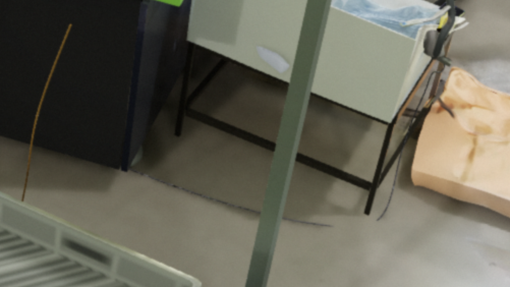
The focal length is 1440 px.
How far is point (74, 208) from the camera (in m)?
4.317
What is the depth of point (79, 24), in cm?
405.6
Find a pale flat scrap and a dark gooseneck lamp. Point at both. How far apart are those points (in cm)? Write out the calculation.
Pale flat scrap: pixel (274, 60), depth ≈ 428.3 cm
Dark gooseneck lamp: pixel (434, 47), depth ≈ 419.7 cm
Offset in the image plane ≈ 46.9 cm
Depth offset = 428.3 − 419.7 = 8.6 cm
Total distance = √(offset in the image plane² + depth offset²) = √(46.9² + 8.6²) = 47.7 cm
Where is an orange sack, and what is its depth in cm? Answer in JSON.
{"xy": [468, 137], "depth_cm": 478.2}
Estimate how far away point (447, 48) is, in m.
4.797
